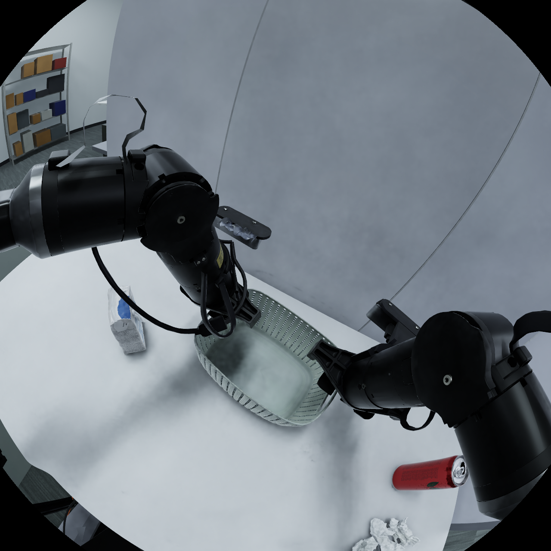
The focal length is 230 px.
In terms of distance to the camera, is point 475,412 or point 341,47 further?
point 341,47

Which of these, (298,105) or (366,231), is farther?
(366,231)

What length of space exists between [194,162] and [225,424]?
18.54 inches

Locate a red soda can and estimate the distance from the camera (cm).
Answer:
(413, 481), 22.3 cm

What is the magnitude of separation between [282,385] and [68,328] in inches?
16.41

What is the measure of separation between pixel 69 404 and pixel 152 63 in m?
0.643

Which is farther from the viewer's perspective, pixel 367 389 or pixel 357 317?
pixel 357 317

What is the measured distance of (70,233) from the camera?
8.6cm

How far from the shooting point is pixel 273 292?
20.01 inches

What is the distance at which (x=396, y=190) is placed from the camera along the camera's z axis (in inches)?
11.50

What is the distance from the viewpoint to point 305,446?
11.89 inches

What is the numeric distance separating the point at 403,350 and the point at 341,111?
0.304 metres

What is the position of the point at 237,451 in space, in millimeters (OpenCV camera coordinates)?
(-57, 266, 273)

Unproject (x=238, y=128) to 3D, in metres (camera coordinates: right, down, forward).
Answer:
(-0.061, -0.244, 0.326)

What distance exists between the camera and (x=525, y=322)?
0.062 m

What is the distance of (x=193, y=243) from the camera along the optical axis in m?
0.160

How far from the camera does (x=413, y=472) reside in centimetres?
23.5

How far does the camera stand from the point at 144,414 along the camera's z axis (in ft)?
0.879
